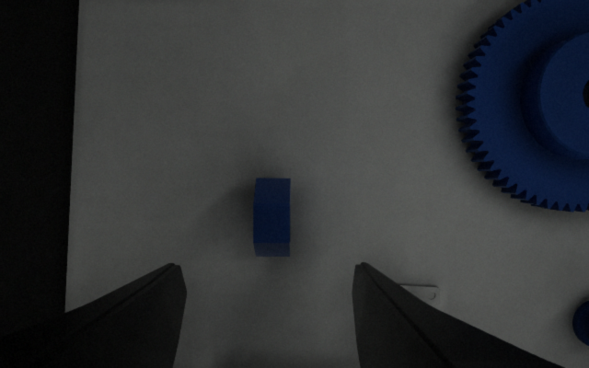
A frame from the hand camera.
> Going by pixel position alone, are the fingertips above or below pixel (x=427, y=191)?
below
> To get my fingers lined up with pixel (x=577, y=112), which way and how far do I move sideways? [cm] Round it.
right by 8 centimetres
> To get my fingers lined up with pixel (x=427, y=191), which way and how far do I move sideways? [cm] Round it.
right by 5 centimetres
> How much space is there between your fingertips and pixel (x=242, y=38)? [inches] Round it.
about 3 inches
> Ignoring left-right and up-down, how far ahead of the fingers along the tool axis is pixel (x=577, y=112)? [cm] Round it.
about 4 centimetres
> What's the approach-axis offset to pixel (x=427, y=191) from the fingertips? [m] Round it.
about 0.04 metres
